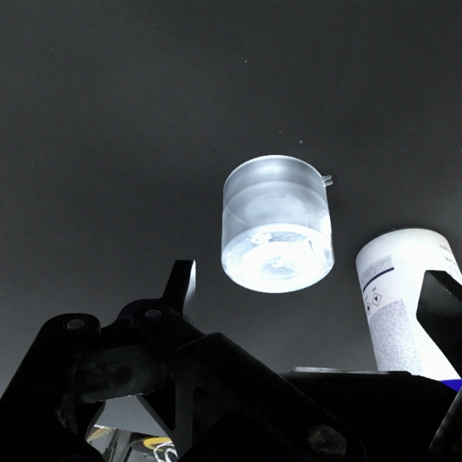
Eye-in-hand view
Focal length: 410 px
Operator: Euclidean distance, fingertips → the clear cylindrical container located at (271, 213) (cm)? Roughly is fine.
Robot: 4 cm
Operator: How much do the fingers need to go left or right to get in line with the spot at (346, 278) (cm)? Roughly is fine.
Robot: right 6 cm
Operator: In gripper coordinates, how is the spot at (395, 188) offset from the fingertips (cm)? Roughly is fine.
Robot: right 6 cm / up 2 cm / forward 8 cm
